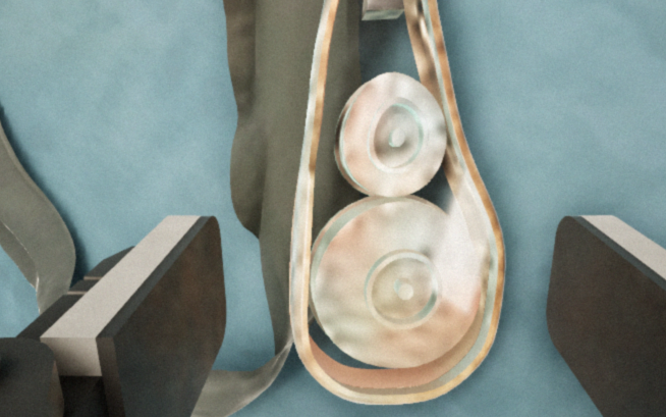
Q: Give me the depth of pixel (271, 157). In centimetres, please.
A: Estimated at 11.0 centimetres.
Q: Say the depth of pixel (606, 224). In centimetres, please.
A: It's roughly 7.3 centimetres from the lens.
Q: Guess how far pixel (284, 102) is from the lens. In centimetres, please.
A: The camera is 10.7 centimetres from pixel (284, 102).
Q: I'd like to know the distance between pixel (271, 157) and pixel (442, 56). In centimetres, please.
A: The distance is about 4.2 centimetres.
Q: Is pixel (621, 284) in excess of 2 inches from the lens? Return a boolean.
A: True
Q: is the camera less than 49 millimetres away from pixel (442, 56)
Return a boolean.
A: False
